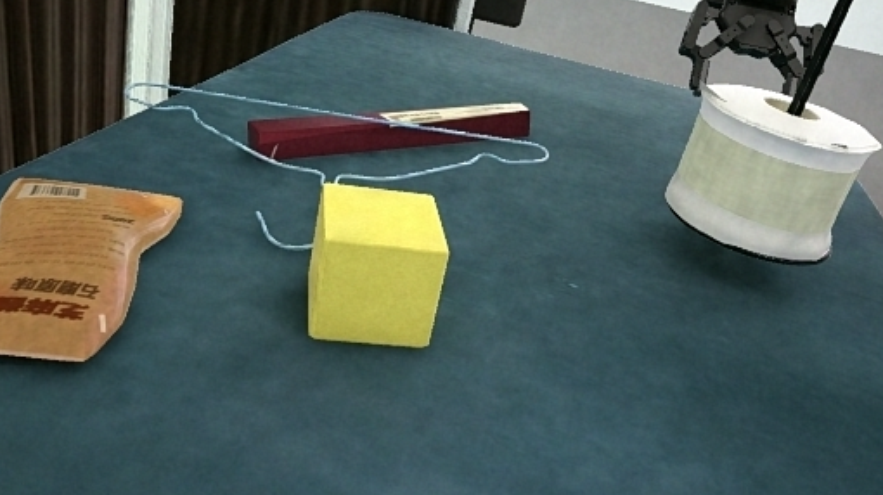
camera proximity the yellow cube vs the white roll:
The yellow cube
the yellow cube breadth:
3 inches
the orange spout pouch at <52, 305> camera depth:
16 inches
